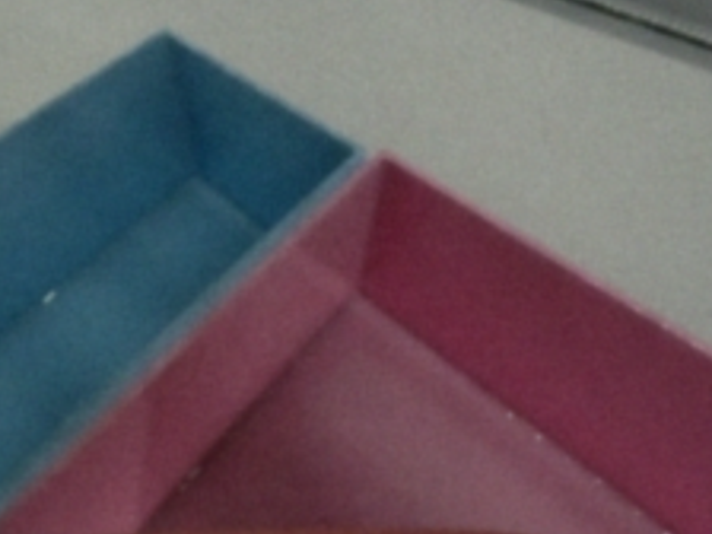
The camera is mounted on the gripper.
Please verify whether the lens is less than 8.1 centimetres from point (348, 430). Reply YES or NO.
NO
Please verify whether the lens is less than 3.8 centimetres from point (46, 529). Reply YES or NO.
NO
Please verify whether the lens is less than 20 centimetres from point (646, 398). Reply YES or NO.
YES
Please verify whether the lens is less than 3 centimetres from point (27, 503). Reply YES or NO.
NO
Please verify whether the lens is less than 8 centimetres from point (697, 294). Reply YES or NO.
NO
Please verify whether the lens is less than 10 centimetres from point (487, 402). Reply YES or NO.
NO
